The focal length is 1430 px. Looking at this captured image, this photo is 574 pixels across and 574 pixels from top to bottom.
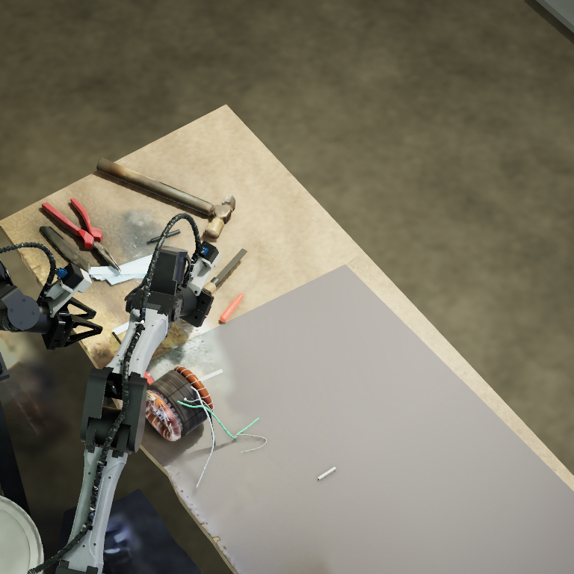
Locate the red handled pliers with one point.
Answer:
(89, 241)

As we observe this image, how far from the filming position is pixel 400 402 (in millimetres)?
2610

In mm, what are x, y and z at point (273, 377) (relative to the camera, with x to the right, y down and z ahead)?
(-24, 166, 2633)

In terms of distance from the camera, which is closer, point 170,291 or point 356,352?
point 170,291

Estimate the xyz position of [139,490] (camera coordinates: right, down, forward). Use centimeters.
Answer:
(-33.0, 45.5, 319.7)

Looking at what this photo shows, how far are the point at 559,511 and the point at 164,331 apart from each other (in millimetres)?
756

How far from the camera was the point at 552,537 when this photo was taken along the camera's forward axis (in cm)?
246.3

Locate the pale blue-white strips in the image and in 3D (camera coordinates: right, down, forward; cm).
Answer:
(95, 271), at (-36.8, -2.9, 274.8)

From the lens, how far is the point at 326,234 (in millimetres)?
2828

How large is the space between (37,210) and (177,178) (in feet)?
0.94

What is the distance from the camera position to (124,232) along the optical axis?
281.6 centimetres

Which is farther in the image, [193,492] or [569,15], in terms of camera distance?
[569,15]

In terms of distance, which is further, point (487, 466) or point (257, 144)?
point (257, 144)

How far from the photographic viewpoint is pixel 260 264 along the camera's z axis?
2.78 metres

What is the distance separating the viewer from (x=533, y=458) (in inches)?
100.45

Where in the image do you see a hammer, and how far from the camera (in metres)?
[160, 190], 2.850 metres

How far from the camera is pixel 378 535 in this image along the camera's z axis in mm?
2456

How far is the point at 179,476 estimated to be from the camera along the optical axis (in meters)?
2.51

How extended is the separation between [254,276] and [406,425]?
43.0 centimetres

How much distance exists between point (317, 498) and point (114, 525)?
0.82m
